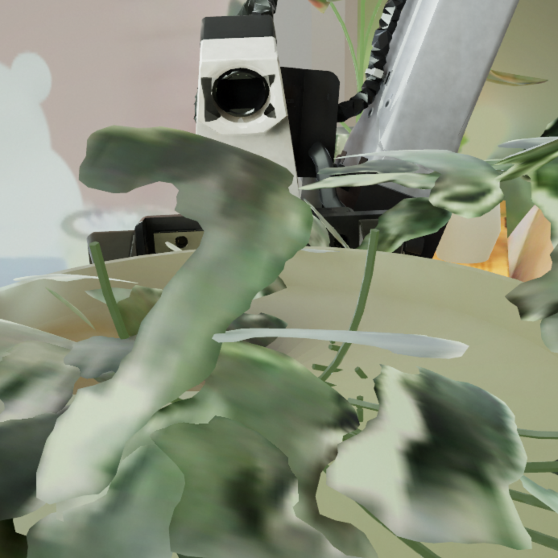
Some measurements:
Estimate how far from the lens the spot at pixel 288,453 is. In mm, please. Roughly 75 millimetres from the viewpoint.
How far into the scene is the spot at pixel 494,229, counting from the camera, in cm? Estimated at 84.3 centimetres.
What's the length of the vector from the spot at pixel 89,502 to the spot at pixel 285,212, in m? That's roughly 0.034 metres.
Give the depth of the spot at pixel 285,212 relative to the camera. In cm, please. 6.0 centimetres, roughly.
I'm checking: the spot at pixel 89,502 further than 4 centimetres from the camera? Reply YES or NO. YES
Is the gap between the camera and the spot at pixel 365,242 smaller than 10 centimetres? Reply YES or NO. NO
